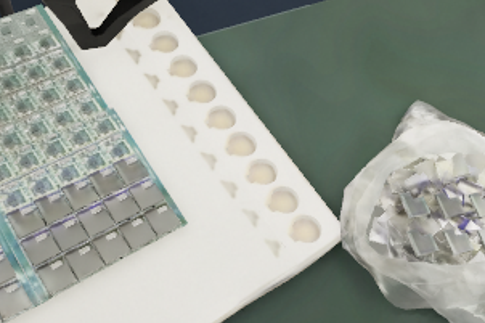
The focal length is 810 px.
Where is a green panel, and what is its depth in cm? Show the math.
Location: (39, 188)
Endpoints: (4, 235), (145, 158)
Size in pixels = √((145 - 4)² + (235 - 158)²) = 161 px
True size ≈ 10.6 cm
Depth = focal length × true size / size in pixels = 810 × 10.6 / 161 = 53.3 cm
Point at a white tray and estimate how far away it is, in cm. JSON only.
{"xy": [254, 155], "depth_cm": 61.9}
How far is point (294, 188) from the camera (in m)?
0.611
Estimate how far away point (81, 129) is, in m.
0.587
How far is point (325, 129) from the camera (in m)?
0.664
